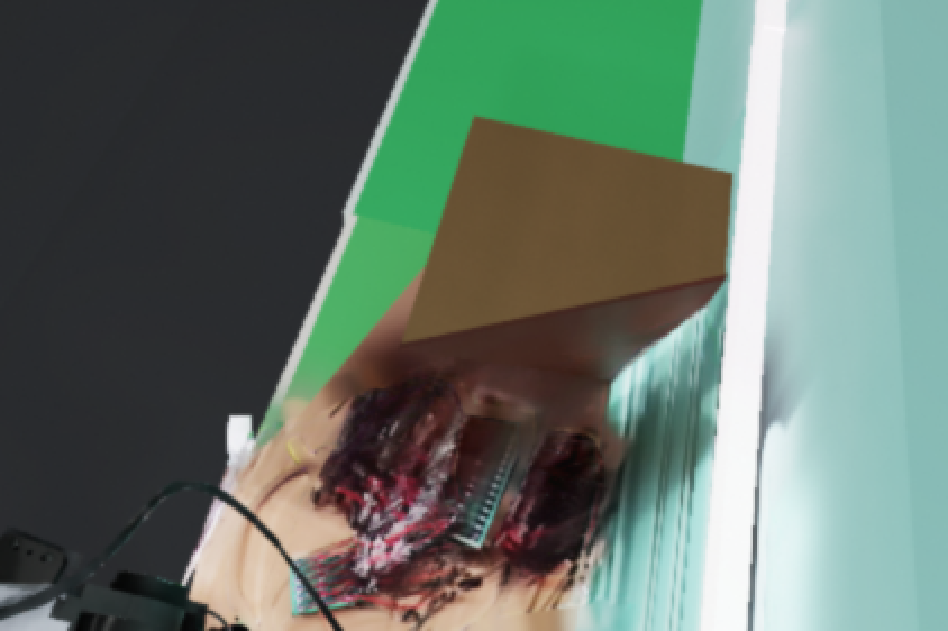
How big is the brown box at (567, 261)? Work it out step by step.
Physical size ≈ 26.2 cm
Opposite edges: (435, 232), (714, 294)
Size in pixels = √((714 - 435)² + (294 - 232)²) = 286 px
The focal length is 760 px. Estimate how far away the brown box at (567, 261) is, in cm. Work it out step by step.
Depth = focal length × physical size / size in pixels = 760 × 26.2 / 286 = 69.6 cm
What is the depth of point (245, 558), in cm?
74.6
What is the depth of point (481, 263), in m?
0.675
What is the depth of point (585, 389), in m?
0.854
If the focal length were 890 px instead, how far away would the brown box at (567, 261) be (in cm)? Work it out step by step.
Depth = focal length × physical size / size in pixels = 890 × 26.2 / 286 = 81.5 cm
